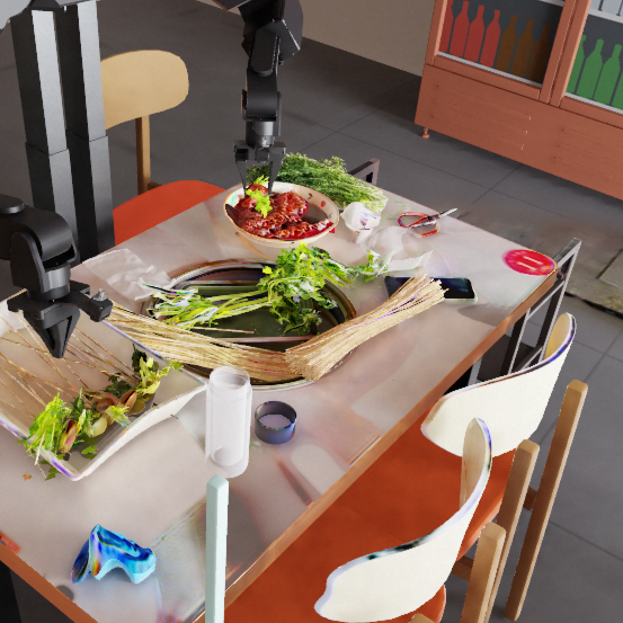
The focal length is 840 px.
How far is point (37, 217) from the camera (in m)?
1.120
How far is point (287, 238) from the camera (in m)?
1.660
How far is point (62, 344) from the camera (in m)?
1.198
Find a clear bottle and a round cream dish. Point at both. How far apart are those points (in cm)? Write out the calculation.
Clear bottle: at (237, 395), depth ≈ 112.2 cm
Round cream dish: at (323, 205), depth ≈ 177.9 cm
Difference in the image plane ≈ 40.5 cm
Depth difference = 177.9 - 112.2 = 65.7 cm
Straight-line distance = √(difference in the image plane² + depth difference²) = √(40.5² + 65.7²) = 77.2 cm
